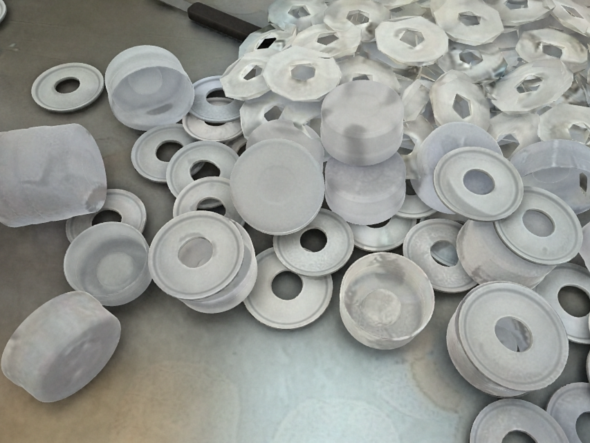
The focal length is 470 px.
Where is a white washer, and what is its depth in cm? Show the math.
Position in the image: (222, 232)
Edge pixels: (161, 289), (230, 220)
Size in pixels = √((230 - 161)² + (289 - 220)²) = 98 px
Actual size ≈ 5.5 cm
Depth = focal length × actual size / size in pixels = 470 × 5.5 / 98 = 26.4 cm
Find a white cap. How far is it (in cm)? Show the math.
Position in the image: (158, 75)
Edge pixels: (108, 97), (188, 76)
Size in pixels = √((188 - 108)² + (97 - 76)²) = 83 px
Actual size ≈ 5.6 cm
Depth = focal length × actual size / size in pixels = 470 × 5.6 / 83 = 31.7 cm
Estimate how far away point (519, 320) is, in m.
0.26
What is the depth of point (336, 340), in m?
0.28
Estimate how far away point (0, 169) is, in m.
0.27
